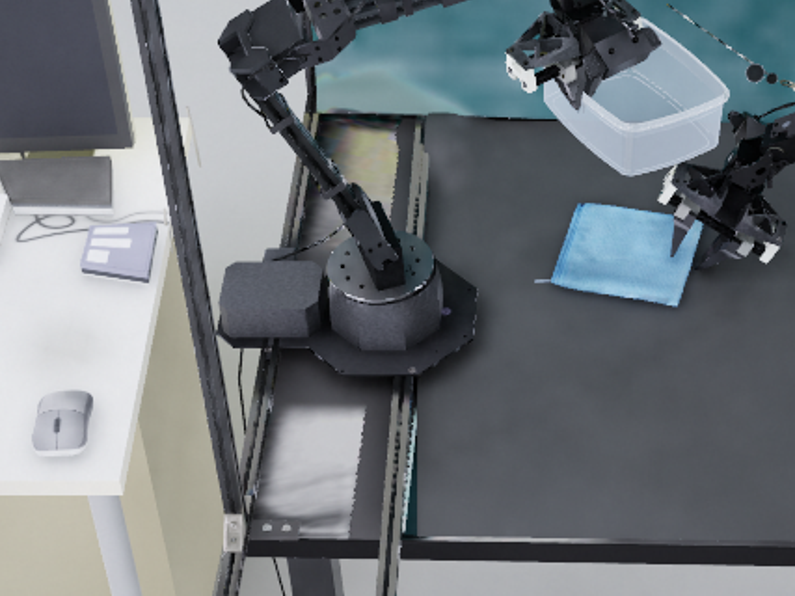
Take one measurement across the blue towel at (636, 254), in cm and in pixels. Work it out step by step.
Real size ~ 15.7 cm
Edge pixels: (564, 242), (690, 263)
Size in the image = sqrt((690 - 564)**2 + (263 - 242)**2) = 128 px
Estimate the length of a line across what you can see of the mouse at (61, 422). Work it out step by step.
Real size ~ 5.8 cm
Edge pixels: (35, 422), (88, 422)
Size in the image = 88 - 35 = 53 px
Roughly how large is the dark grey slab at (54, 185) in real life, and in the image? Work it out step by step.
Real size ~ 14.4 cm
Edge pixels: (0, 185), (113, 185)
Size in the image = 113 - 0 = 113 px
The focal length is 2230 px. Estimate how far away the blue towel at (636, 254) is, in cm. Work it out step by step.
Depth = focal length * real size / size in the image = 2230 * 15.7 / 128 = 273.5 cm
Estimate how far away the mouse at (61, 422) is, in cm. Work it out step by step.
Depth = focal length * real size / size in the image = 2230 * 5.8 / 53 = 244.0 cm
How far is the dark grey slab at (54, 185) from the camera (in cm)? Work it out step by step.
Depth = focal length * real size / size in the image = 2230 * 14.4 / 113 = 284.2 cm
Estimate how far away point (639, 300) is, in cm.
263.5
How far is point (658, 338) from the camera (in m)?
2.587
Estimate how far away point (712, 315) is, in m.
2.612
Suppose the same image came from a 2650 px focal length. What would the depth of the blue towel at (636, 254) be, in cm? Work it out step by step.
Depth = focal length * real size / size in the image = 2650 * 15.7 / 128 = 325.0 cm
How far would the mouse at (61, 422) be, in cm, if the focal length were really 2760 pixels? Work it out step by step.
Depth = focal length * real size / size in the image = 2760 * 5.8 / 53 = 302.0 cm
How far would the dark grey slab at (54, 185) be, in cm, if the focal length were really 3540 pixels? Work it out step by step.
Depth = focal length * real size / size in the image = 3540 * 14.4 / 113 = 451.1 cm
